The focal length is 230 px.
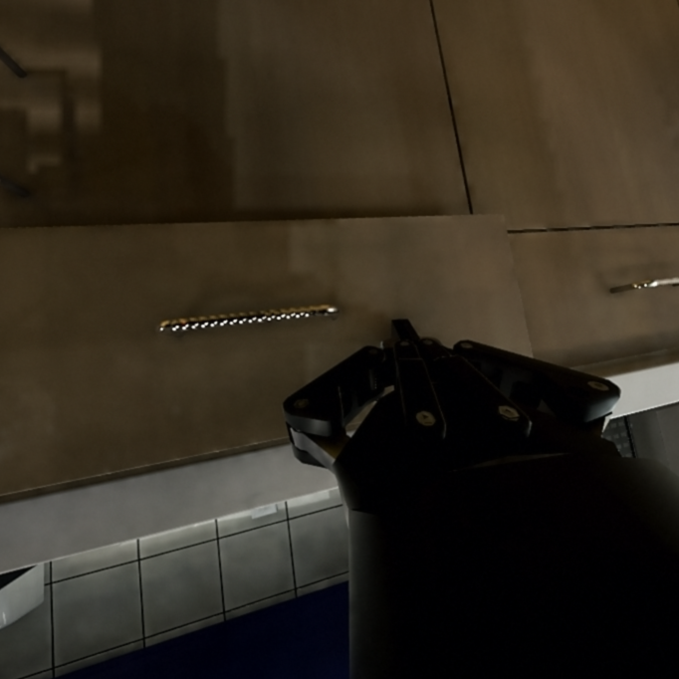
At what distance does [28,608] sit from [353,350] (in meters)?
1.11

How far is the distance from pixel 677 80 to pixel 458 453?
2.146ft

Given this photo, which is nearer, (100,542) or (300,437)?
(300,437)

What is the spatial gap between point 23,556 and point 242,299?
0.18m

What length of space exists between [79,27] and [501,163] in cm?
41.1

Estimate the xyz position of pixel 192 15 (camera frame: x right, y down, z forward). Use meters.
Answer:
(-0.135, -0.303, 0.203)

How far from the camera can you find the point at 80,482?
154 mm

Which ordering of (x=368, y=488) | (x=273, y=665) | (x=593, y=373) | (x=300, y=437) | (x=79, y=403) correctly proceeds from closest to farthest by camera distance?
(x=368, y=488) < (x=300, y=437) < (x=79, y=403) < (x=593, y=373) < (x=273, y=665)

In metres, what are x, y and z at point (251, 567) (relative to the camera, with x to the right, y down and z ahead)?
(-0.257, 0.674, 0.735)

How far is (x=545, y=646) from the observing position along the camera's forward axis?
24 millimetres

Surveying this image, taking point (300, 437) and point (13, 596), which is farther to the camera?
point (13, 596)

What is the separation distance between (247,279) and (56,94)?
0.23 metres

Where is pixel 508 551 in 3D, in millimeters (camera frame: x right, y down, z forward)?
(22, 27, 30)

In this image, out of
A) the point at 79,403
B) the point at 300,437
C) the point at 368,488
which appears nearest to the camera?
the point at 368,488

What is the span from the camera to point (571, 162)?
25.2 centimetres

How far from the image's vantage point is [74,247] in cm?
14.9

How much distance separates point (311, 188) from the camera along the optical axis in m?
0.21

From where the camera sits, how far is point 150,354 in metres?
0.15

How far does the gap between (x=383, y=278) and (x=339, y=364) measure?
0.10 metres

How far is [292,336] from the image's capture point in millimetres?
163

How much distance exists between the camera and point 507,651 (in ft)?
0.08

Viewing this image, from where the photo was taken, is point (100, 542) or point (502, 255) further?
point (502, 255)

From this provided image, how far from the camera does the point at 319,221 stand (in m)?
0.17
